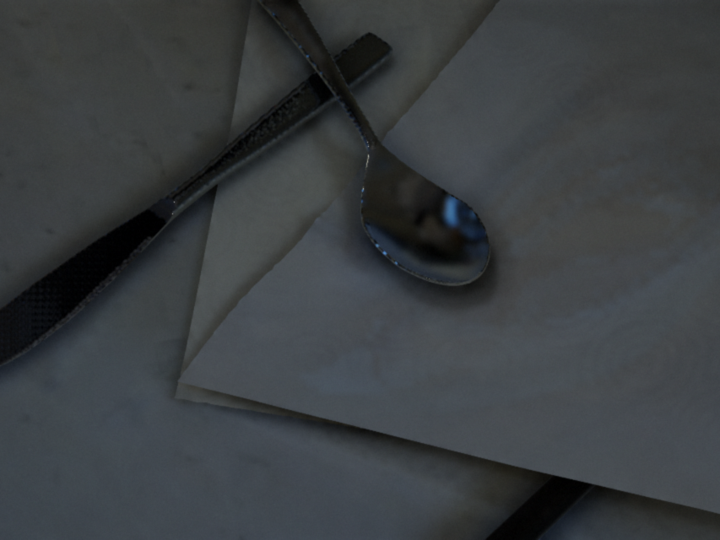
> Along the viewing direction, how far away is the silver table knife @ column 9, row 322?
About 772 millimetres
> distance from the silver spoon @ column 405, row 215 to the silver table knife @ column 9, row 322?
About 150 millimetres
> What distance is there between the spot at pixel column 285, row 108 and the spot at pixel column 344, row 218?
About 52 millimetres
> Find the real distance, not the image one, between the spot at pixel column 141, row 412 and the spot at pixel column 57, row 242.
About 78 millimetres
